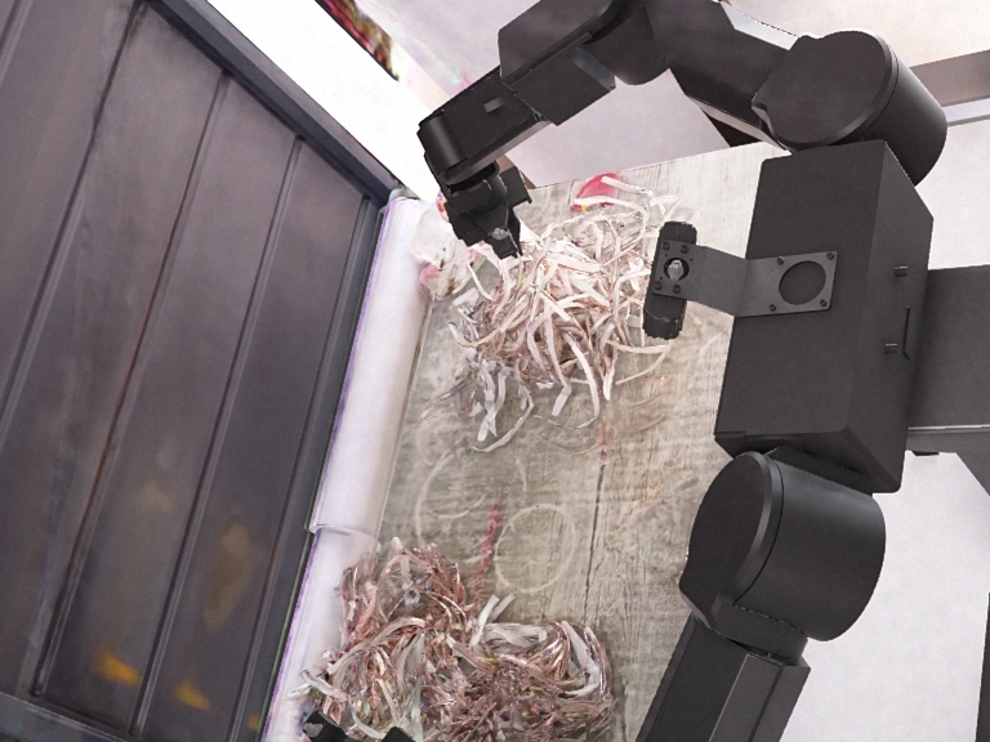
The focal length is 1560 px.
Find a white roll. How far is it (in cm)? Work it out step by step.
Location: (359, 504)
Edges: (349, 361), (416, 377)
Apparent size = sqrt((416 - 349)**2 + (377 - 361)**2) = 69 px
Real size ~ 9.5 cm
Depth = focal length * real size / apparent size = 1560 * 9.5 / 69 = 214.8 cm
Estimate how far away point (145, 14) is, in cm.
192.7
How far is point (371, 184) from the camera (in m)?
2.24
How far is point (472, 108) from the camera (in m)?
1.72
